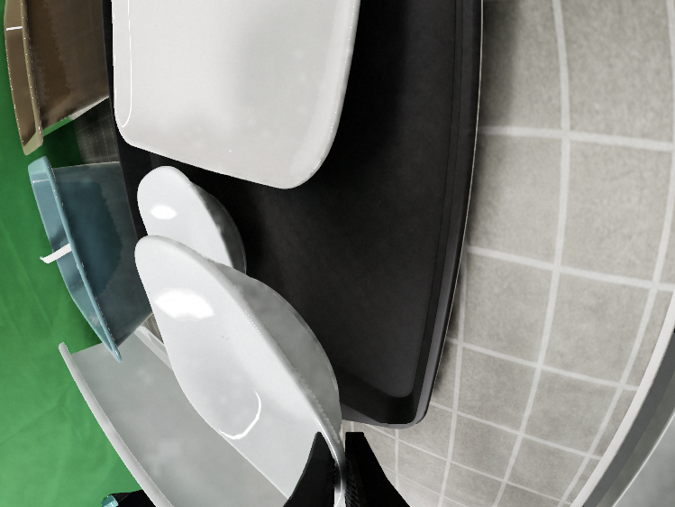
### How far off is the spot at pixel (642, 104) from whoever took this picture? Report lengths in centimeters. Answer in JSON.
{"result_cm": 8.4}

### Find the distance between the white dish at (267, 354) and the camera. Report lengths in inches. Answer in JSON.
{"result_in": 6.2}

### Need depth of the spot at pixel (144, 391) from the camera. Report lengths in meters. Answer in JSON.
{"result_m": 0.417}

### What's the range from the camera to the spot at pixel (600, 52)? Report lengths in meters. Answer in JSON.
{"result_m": 0.086}

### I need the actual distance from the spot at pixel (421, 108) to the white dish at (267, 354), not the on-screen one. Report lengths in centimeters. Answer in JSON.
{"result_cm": 11.8}

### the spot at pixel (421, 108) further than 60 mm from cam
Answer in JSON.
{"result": true}

